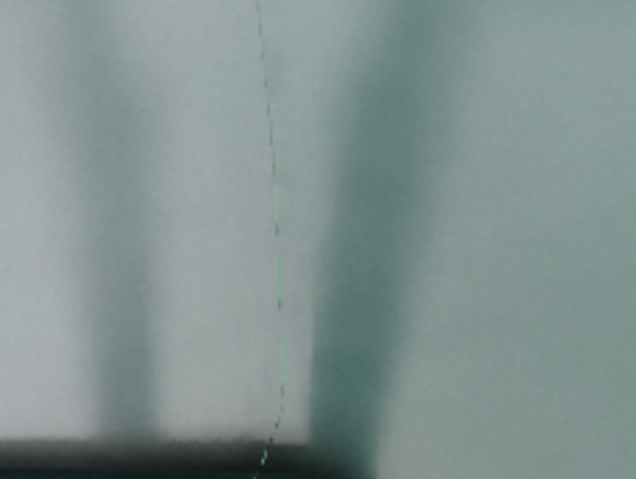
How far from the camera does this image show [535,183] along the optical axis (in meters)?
0.176

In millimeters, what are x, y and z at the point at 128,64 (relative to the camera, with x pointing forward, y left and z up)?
(169, 29, 27)

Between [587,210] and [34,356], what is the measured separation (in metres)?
0.091

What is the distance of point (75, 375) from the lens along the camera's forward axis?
0.588ft

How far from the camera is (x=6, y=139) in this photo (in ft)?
0.559

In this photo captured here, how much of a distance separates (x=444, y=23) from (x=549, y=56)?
17 mm

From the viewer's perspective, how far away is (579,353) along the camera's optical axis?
0.183 meters

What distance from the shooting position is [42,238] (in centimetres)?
17.4

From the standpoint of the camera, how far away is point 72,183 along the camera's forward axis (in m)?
0.172

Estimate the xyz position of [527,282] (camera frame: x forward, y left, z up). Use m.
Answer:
(0.180, -0.033, -0.007)

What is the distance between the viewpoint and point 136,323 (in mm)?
178

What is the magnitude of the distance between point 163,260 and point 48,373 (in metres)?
0.027

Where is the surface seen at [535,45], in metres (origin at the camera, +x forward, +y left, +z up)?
(0.172, -0.033, 0.030)

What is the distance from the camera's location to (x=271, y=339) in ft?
0.590

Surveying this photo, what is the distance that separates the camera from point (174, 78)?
170mm
